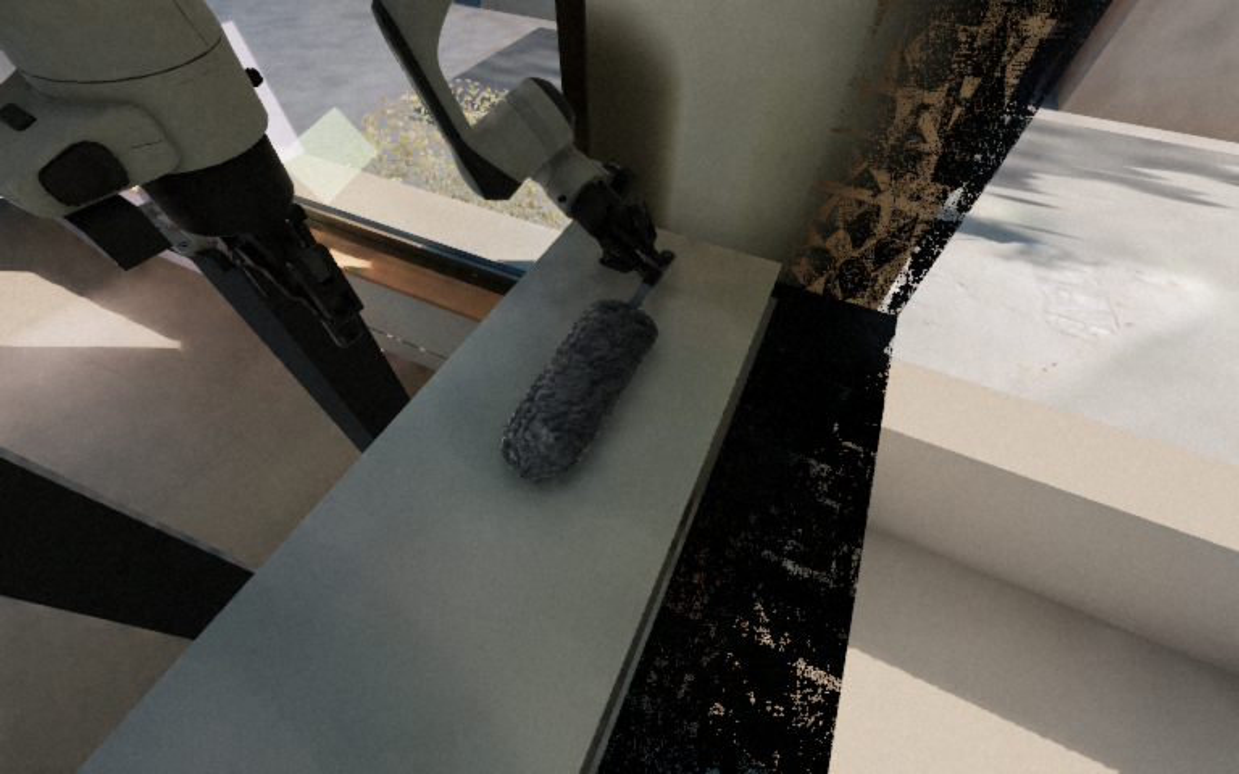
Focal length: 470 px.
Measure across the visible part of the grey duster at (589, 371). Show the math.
Physical size ≈ 10.6 cm
Endpoints: (556, 349), (622, 393)
Size in the image = sqrt((622 - 556)^2 + (393 - 349)^2) = 79 px
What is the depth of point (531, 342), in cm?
71.6
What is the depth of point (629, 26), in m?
0.664
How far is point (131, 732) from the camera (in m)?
0.426
